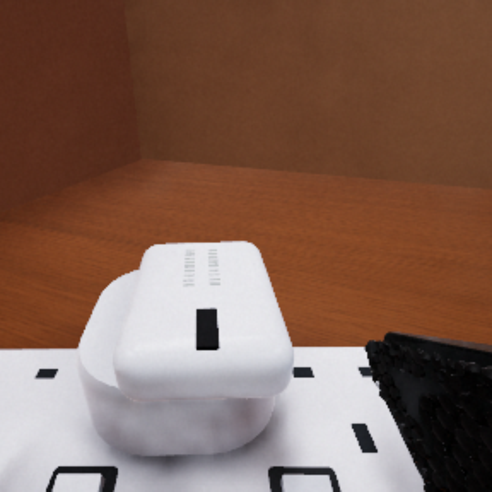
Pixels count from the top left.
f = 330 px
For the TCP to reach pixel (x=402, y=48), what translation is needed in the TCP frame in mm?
207 right / 160 up / 301 forward
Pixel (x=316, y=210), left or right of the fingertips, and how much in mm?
112 right
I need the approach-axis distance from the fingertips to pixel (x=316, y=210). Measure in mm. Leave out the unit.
240
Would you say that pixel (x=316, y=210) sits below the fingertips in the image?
no
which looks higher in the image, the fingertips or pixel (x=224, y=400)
the fingertips
